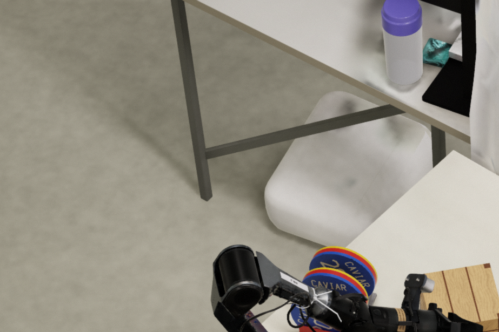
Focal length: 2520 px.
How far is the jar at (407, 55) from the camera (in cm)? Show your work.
Physical size ≈ 7.5 cm
Edge pixels: (385, 57), (422, 54)
Size in the image = sqrt((422 - 385)^2 + (57 - 54)^2) = 37 px
Distance from the camera = focal length * physical size / size in the image = 2520 * 7.5 / 37 = 510.8 cm
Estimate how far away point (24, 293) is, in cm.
579.8
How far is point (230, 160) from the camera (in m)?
6.02
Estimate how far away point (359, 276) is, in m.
4.66
